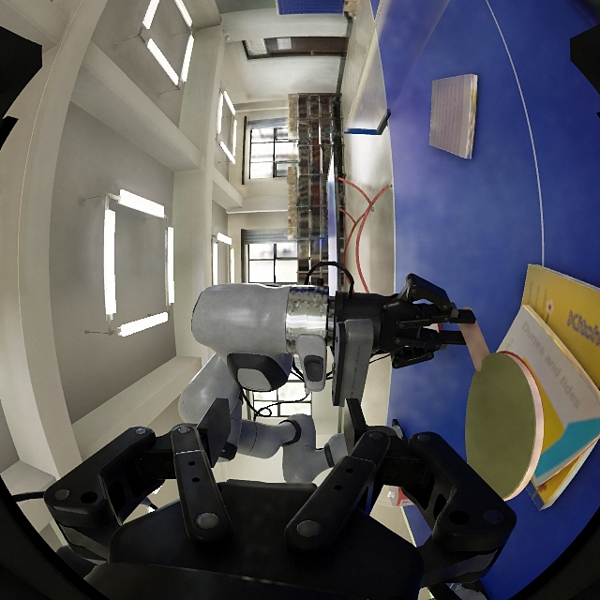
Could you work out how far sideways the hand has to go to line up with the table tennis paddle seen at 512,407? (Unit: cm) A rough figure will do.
20 cm to the right, approximately.
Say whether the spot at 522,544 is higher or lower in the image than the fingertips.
In the image, the spot at 522,544 appears lower than the fingertips.
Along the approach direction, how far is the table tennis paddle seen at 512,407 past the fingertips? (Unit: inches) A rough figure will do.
Around 2 in to go.
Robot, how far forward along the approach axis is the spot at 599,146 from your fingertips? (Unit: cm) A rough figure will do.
4 cm ahead.
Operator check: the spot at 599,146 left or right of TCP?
Right, as far as I can tell.
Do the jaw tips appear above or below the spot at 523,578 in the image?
The jaw tips appear above the spot at 523,578 in the image.
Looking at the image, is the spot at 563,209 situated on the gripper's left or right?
That's right.
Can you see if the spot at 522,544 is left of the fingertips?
No
